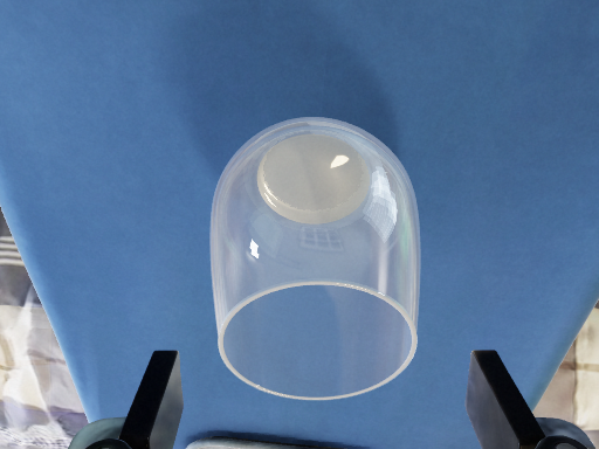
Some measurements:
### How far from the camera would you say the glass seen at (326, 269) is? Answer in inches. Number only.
7.0

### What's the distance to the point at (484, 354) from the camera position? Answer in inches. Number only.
6.2

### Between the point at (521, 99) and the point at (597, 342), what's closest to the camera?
point at (521, 99)

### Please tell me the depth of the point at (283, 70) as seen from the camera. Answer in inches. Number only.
9.4

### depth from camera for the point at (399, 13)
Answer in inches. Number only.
8.7

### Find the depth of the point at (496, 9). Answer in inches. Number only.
8.6

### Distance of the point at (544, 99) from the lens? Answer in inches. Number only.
9.5

